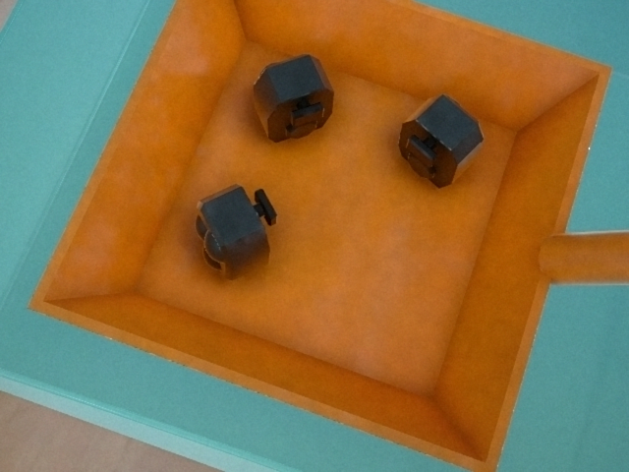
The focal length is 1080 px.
**Question:** Where along the depth axis is the black block at (x=301, y=84), counting from the camera?
**Answer:** 0.318 meters.

**Question:** Where along the depth axis is the spot at pixel (x=349, y=238), counting from the camera?
**Answer:** 0.329 meters.

**Question:** Where along the depth axis is the spot at pixel (x=151, y=206), counting from the camera?
**Answer:** 0.323 meters.

